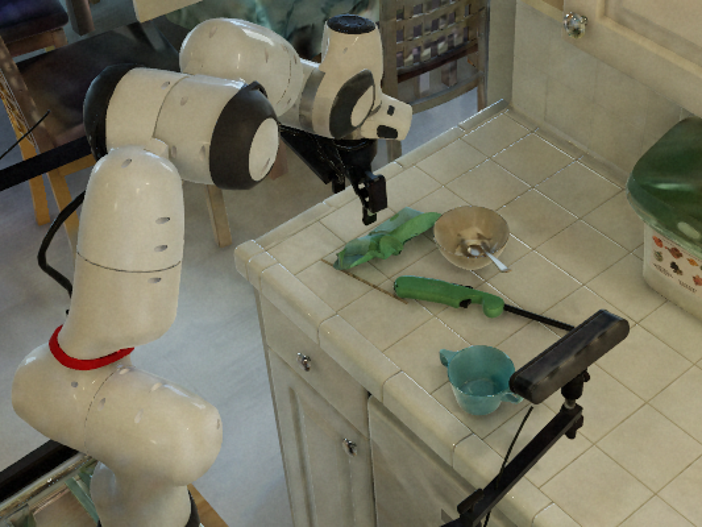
[INFO] more distant of the green lighter at (432,286) / the spot at (440,16): The spot at (440,16)
[INFO] the towel at (410,224) compared to the spot at (532,1), nearer: The spot at (532,1)
[INFO] distance camera to the blue cup at (480,386): 1.72 meters
[INFO] nearest pick (the bowl at (494,235), the spot at (135,413)): The spot at (135,413)
[INFO] farther from lens, the spot at (593,29) or the spot at (150,178): The spot at (593,29)
[INFO] the spot at (297,169) camera range: 3.54 meters
